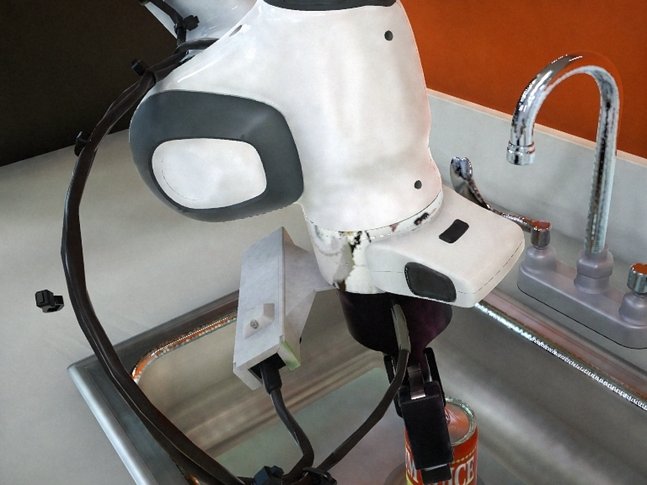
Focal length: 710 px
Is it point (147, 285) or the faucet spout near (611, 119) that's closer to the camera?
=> The faucet spout near (611, 119).
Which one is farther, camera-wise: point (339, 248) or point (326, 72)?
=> Point (339, 248).
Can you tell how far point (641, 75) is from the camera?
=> 62.8 centimetres.
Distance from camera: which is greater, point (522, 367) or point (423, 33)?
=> Point (423, 33).
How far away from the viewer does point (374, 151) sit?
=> 38.3 centimetres.
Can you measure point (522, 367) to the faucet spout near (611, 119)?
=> 22.9 centimetres.
